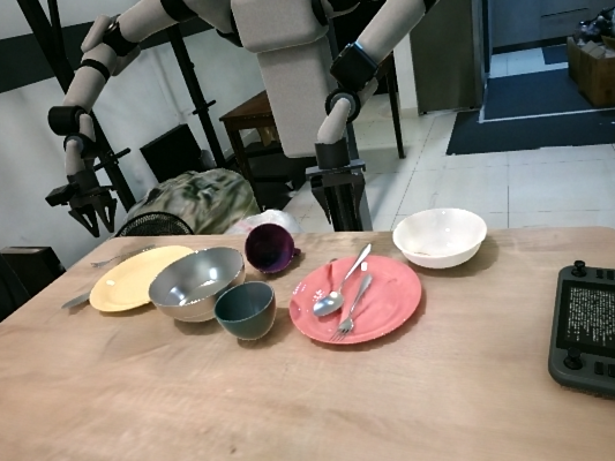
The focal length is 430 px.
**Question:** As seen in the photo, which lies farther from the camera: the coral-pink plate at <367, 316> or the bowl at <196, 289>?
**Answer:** The bowl is the more distant one.

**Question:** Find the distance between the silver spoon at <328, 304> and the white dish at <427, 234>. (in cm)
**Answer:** The distance is about 24.9 cm.

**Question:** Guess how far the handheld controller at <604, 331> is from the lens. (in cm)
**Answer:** The depth is 52.1 cm.

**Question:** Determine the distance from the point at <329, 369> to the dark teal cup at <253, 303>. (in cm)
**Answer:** Straight line: 19.5 cm.

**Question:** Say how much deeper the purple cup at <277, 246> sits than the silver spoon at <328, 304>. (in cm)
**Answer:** 17.5 cm more distance.

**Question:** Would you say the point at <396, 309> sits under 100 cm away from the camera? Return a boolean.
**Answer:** true

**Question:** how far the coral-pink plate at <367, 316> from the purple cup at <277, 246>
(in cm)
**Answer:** 29.1 cm or so.

